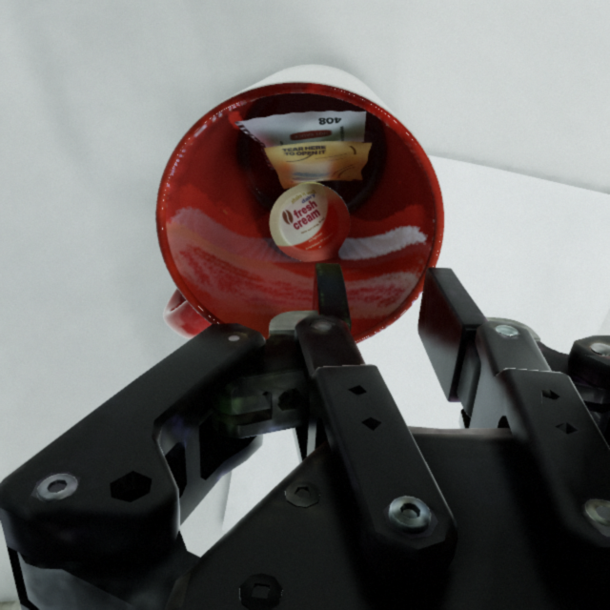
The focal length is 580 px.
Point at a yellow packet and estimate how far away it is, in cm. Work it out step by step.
Pixel: (302, 169)
Edges: (273, 167), (367, 159)
Span in pixels = sqrt((367 - 273)**2 + (167 - 159)**2) = 94 px
True span ~ 3.8 cm
Distance = focal length * true span / span in pixels = 580 * 3.8 / 94 = 23.4 cm
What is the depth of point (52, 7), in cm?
25.3
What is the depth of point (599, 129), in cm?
26.9
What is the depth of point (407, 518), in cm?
7.0
